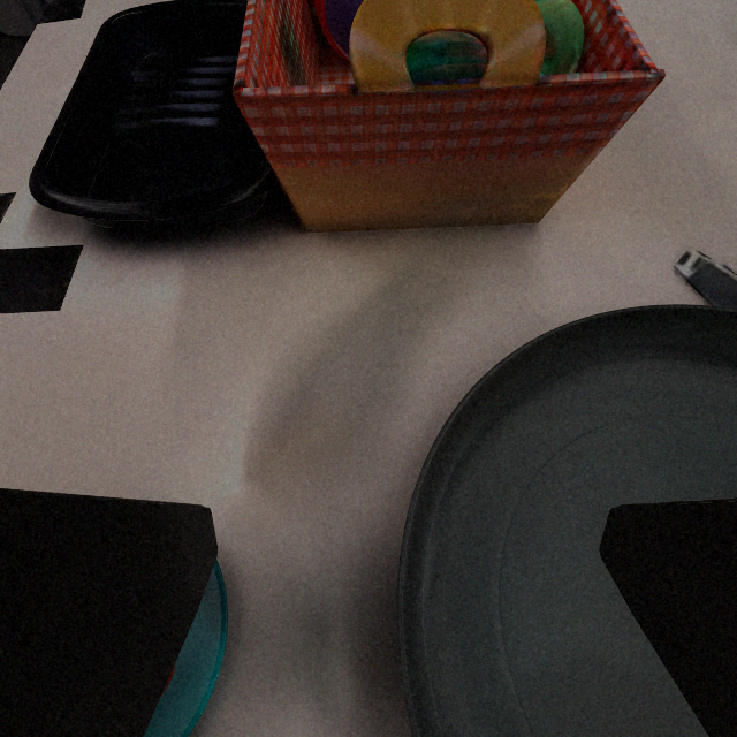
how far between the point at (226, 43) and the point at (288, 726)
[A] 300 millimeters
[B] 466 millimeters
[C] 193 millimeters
B

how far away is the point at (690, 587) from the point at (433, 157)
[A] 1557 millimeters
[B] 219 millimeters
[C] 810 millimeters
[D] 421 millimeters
B

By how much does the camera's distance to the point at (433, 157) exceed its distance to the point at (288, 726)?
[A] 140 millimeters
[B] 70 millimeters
B

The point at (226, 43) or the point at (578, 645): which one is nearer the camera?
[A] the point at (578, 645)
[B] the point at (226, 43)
A

